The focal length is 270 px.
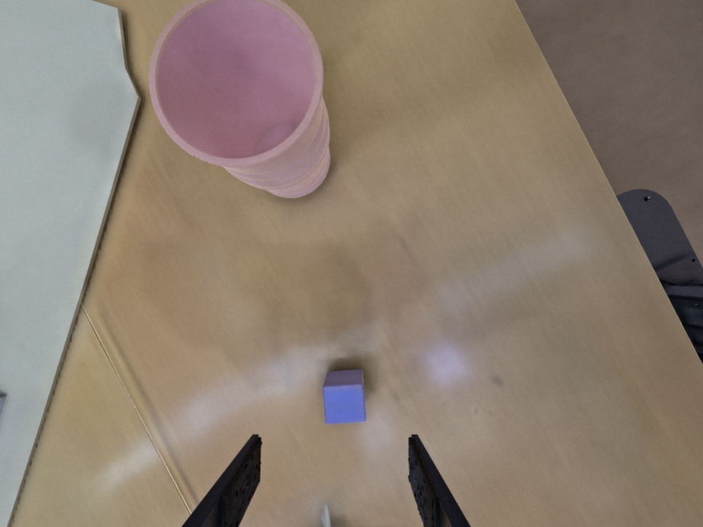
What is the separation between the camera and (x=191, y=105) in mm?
146

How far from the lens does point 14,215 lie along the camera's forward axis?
224 mm

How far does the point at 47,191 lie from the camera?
224 mm

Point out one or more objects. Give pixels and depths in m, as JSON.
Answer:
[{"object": "pink ribbed cup", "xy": [238, 93], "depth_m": 0.174}, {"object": "purple cube", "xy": [346, 402], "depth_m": 0.196}]

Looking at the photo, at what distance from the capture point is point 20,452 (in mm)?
224

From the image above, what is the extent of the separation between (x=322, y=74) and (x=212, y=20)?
63mm

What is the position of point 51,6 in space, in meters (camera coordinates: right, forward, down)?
(-0.246, 0.223, -0.210)

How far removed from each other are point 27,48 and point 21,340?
24.3 centimetres

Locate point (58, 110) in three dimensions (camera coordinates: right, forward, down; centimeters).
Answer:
(-24.3, 22.4, -12.6)

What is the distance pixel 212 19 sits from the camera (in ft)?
0.430

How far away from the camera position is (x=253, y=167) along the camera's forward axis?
128 mm

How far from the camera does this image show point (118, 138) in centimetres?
22.2

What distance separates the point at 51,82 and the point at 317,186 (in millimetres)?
237

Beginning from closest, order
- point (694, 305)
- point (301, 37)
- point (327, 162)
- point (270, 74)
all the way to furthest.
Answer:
point (301, 37)
point (270, 74)
point (327, 162)
point (694, 305)

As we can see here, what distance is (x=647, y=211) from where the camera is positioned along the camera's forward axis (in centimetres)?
58.9

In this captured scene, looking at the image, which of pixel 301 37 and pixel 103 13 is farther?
pixel 103 13

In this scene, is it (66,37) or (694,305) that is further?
(694,305)

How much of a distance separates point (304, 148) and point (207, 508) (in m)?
0.163
